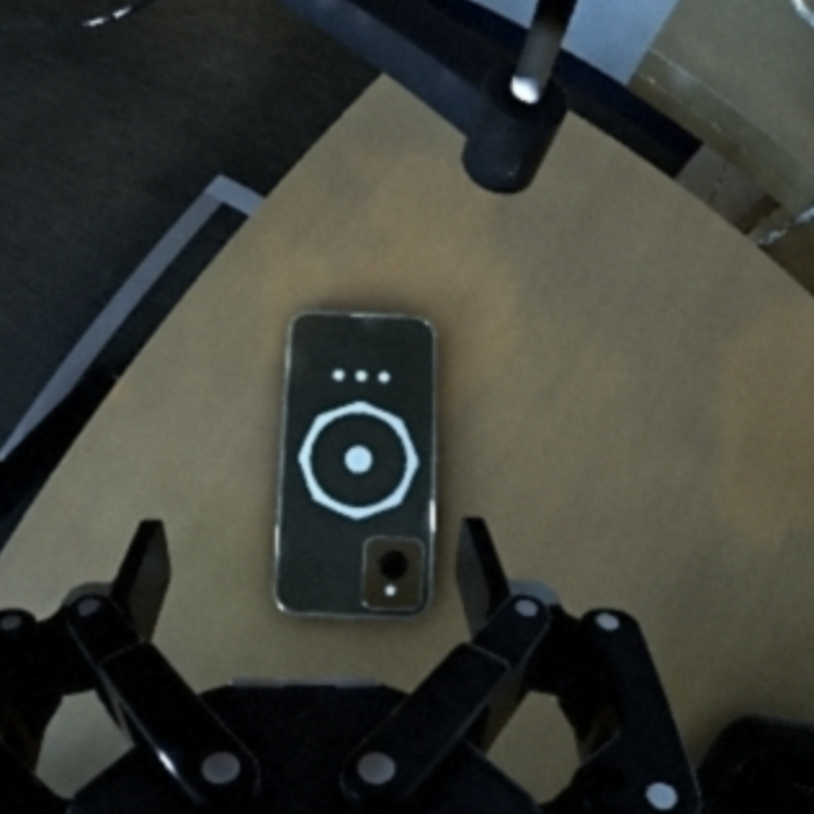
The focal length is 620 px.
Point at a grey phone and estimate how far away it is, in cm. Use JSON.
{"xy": [343, 431], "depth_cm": 29.4}
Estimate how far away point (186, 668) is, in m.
0.287
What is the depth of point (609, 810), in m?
0.085
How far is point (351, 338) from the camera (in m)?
0.301
